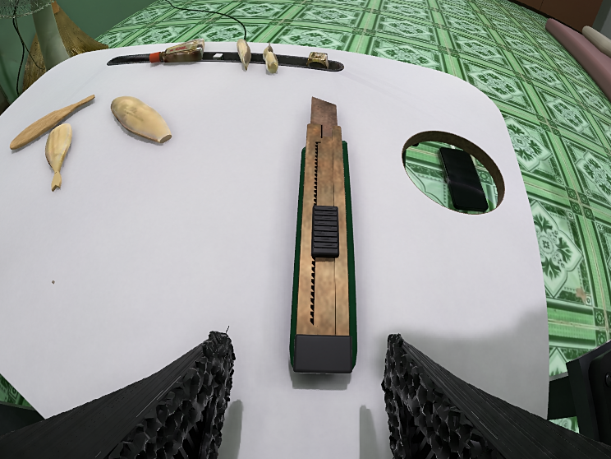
As far as I can tell, the carved pale wooden fish @ (55, 138) is 0.200 m from the camera.
A straight line from the flat brown wooden paddle @ (42, 122) to the white fan @ (48, 25) would be 0.778 m long.
Measured in 3D, the distance from the black phone @ (466, 193) to the carved pale wooden fish @ (55, 138) is 0.583 m.
Relative to the camera, the utility knife @ (319, 343) sits at a depth of 0.119 m.
The black phone @ (466, 193) is farther from the camera than the point at (77, 368) by 0.379 m.
Measured from the camera, the white fan @ (48, 25) is 0.548 m away.
The flat brown wooden paddle @ (42, 122) lies at roughly 0.217 m from the camera.
